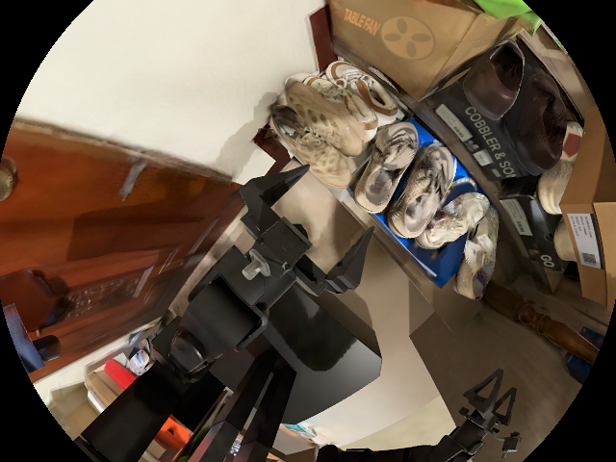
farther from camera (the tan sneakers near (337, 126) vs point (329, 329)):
point (329, 329)
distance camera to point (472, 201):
38.7 centimetres
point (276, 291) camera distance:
19.6 centimetres
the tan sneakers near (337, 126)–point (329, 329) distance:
59.2 centimetres
